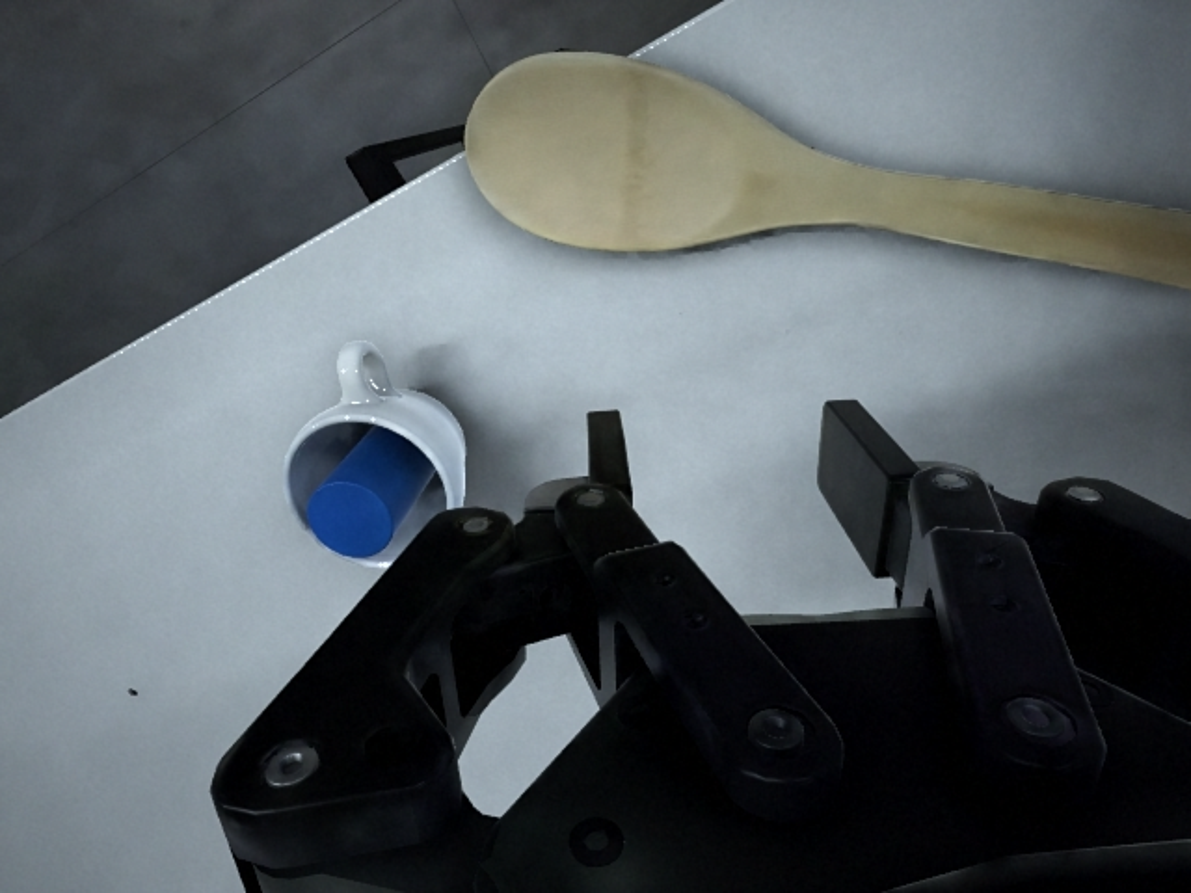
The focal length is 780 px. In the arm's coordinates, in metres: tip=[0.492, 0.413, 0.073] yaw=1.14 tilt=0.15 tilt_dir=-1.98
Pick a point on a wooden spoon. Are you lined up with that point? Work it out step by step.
Wooden spoon: at (600, 168)
Going straight down, the gripper lands at: (710, 303)
Offset right in the picture: about -0.037 m
Offset up in the picture: about 0.047 m
Picture right, in the arm's axes = (cos(yaw), sin(yaw)) = (cos(1.14), sin(1.14)) = (0.418, 0.909)
Picture up, in the arm's axes = (-sin(yaw), cos(yaw)) = (-0.909, 0.418)
Move = offset right * picture right + offset up * picture up = -0.037 * (0.418, 0.909) + 0.047 * (-0.909, 0.418) = (-0.058, -0.014) m
Goal = tip + move = (0.492, 0.413) + (-0.058, -0.014) = (0.434, 0.399) m
Distance to move = sqrt((-0.058)^2 + (-0.014)^2) = 0.060 m
Lined up (within 0.02 m)? 0.060 >= 0.02, so no
